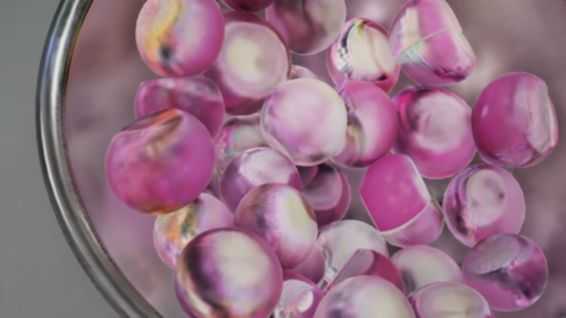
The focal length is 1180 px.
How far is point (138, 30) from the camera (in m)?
0.636
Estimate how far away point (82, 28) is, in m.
0.615
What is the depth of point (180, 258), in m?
0.563
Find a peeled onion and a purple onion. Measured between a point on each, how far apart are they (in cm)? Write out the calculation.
Peeled onion: pixel (140, 159), depth ≈ 57.6 cm
Purple onion: pixel (458, 61), depth ≈ 68.2 cm
Offset across the image ≈ 18.0 cm
Depth offset = 68.2 - 57.6 = 10.6 cm
Total distance = √(offset across the image² + depth offset²) = √(18.0² + 10.6²) = 20.9 cm
